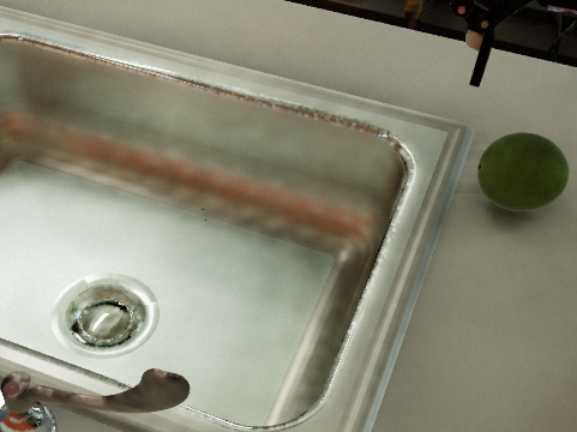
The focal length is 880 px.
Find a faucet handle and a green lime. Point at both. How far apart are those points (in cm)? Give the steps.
Faucet handle: pixel (167, 388), depth ≈ 45.6 cm
Green lime: pixel (529, 173), depth ≈ 62.2 cm
Gap in the image plane ≈ 28.3 cm
Depth gap = 62.2 - 45.6 = 16.6 cm
Straight-line distance = √(gap in the image plane² + depth gap²) = √(28.3² + 16.6²) = 32.8 cm
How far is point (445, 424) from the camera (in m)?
0.551
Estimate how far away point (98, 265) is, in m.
0.782
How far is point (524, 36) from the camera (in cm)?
86.4
